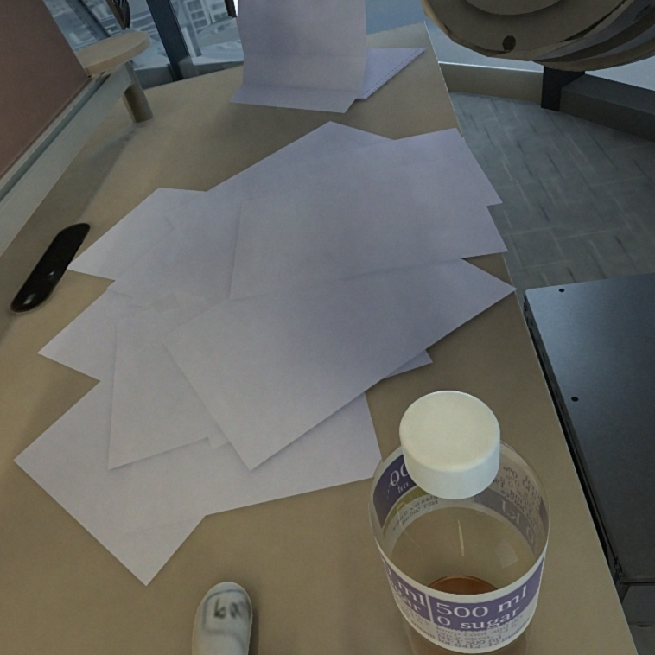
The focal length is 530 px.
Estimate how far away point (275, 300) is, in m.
0.567
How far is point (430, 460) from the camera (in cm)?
15.6
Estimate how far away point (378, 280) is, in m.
0.549
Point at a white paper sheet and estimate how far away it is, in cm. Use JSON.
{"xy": [317, 238], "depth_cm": 62.7}
